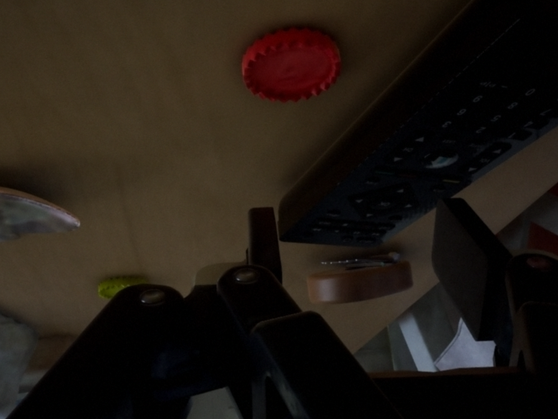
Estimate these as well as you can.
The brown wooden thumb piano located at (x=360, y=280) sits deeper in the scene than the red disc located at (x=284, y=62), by 6.4 inches.
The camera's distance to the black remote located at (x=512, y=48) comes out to 6.7 inches.
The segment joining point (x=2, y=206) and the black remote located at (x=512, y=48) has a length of 8.7 inches.
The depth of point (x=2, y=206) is 10.9 inches.
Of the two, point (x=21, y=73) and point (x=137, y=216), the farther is point (x=137, y=216).
